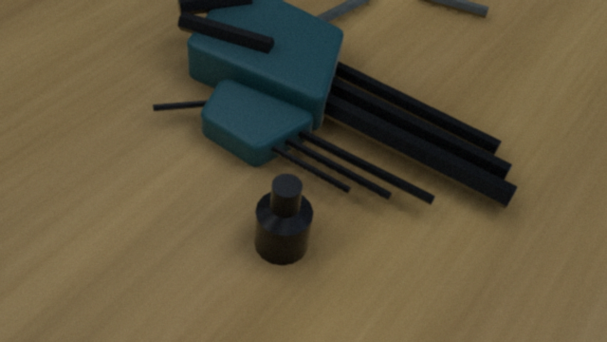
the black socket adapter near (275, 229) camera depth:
212mm
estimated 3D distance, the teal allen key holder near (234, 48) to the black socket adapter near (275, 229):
91mm
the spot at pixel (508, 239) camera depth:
241mm
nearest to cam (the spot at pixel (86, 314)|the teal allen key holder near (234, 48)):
the spot at pixel (86, 314)
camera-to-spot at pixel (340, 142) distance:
267mm
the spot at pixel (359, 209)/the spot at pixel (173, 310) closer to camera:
the spot at pixel (173, 310)
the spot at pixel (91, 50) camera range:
291mm
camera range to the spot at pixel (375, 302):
219mm
